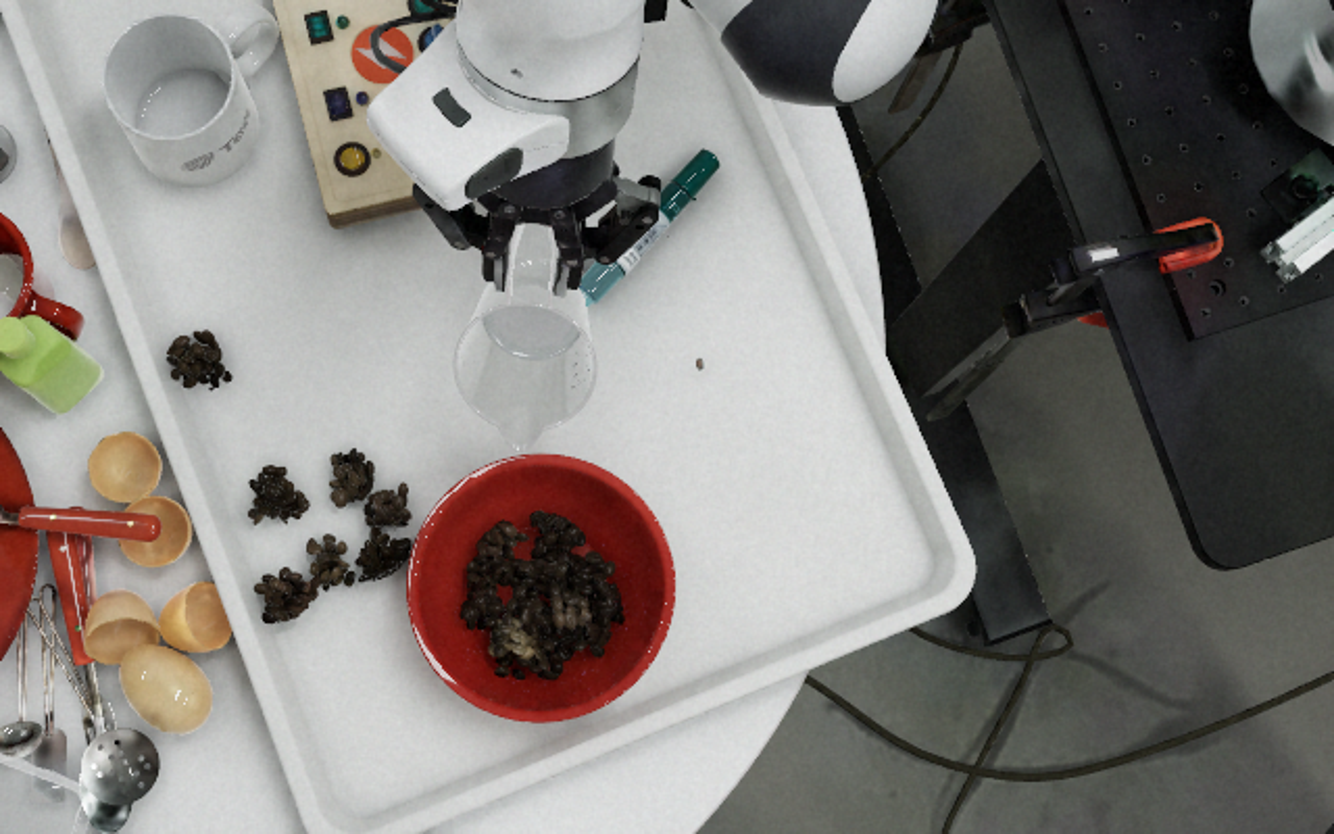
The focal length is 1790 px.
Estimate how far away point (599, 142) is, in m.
0.86
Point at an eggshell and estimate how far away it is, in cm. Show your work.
Pixel: (132, 465)
Edge pixels: (87, 467), (162, 467)
Size in pixels = 162 − 87 = 75 px
True size ≈ 4.5 cm
Distance = focal length × true size / size in pixels = 1790 × 4.5 / 75 = 107.4 cm
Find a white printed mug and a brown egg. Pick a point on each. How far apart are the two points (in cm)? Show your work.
White printed mug: pixel (201, 142), depth ≈ 109.6 cm
Brown egg: pixel (159, 691), depth ≈ 107.4 cm
Difference in the image plane ≈ 33.3 cm
Depth difference = 109.6 − 107.4 = 2.2 cm
Distance = √(difference in the image plane² + depth difference²) = √(33.3² + 2.2²) = 33.4 cm
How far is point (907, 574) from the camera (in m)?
1.17
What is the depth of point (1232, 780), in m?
1.90
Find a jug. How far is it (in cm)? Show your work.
Pixel: (524, 336)
Edge pixels: (475, 309), (597, 373)
Size in pixels = √((597 − 475)² + (373 − 309)²) = 138 px
True size ≈ 8.1 cm
Distance = focal length × true size / size in pixels = 1790 × 8.1 / 138 = 105.1 cm
